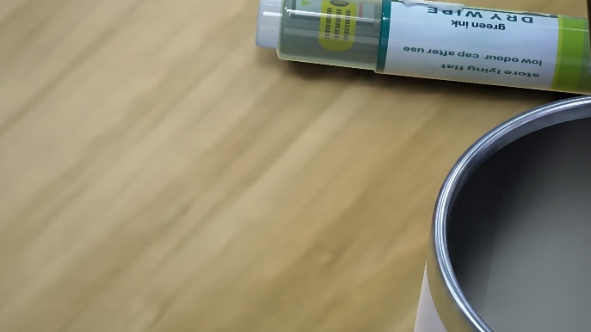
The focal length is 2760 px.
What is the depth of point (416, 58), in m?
0.70
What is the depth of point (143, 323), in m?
0.64
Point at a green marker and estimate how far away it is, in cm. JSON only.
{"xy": [332, 39], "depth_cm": 70.0}
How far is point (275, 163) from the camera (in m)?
0.68
